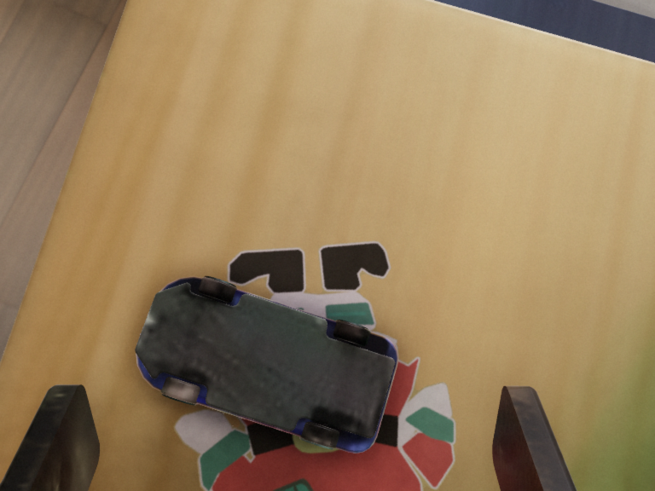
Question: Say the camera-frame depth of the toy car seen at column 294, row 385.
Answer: 17.9 centimetres

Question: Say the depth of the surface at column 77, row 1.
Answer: 123.7 centimetres

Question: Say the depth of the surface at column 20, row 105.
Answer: 119.0 centimetres

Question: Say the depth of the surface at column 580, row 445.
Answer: 20.5 centimetres

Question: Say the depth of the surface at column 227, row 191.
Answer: 21.1 centimetres

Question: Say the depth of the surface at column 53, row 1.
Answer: 123.3 centimetres

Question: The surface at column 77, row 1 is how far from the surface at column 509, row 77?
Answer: 119.8 centimetres

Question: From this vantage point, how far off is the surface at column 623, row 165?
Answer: 22.4 centimetres

